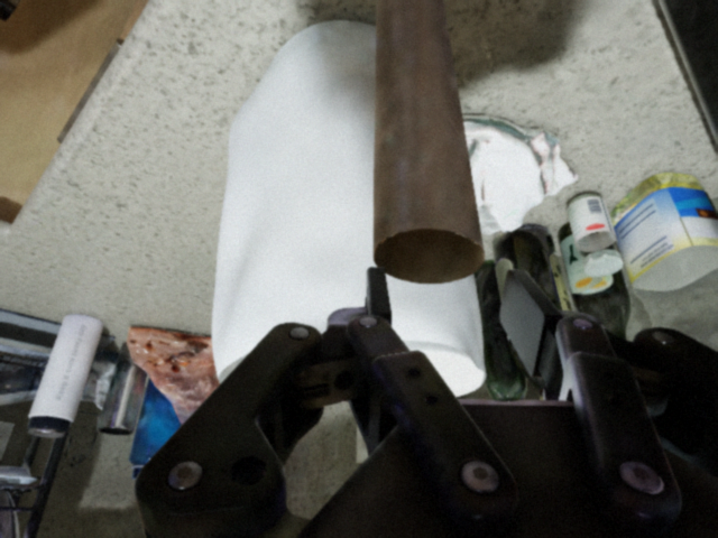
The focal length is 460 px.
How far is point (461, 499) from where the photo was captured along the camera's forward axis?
6.8 cm

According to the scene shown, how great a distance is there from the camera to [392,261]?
0.210m

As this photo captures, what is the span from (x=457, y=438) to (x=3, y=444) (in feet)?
4.410

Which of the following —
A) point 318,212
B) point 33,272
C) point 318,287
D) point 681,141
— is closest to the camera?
point 318,287

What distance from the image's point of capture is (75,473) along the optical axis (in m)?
1.142

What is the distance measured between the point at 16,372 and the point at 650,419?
1112 millimetres

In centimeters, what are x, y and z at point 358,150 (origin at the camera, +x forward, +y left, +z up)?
(30.0, 0.0, 7.8)

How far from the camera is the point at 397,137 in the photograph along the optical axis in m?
0.204

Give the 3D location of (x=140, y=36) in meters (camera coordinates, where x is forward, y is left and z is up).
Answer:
(0.404, 0.194, 0.206)

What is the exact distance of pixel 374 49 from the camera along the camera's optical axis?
1.174 feet

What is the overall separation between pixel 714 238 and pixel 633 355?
0.487 m

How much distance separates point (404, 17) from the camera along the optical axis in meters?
0.249

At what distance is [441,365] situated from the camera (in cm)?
28.1

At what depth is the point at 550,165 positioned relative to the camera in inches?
19.57

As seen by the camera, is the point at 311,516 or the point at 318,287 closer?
the point at 318,287

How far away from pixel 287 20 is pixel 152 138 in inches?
8.45

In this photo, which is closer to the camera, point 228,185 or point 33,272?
point 228,185
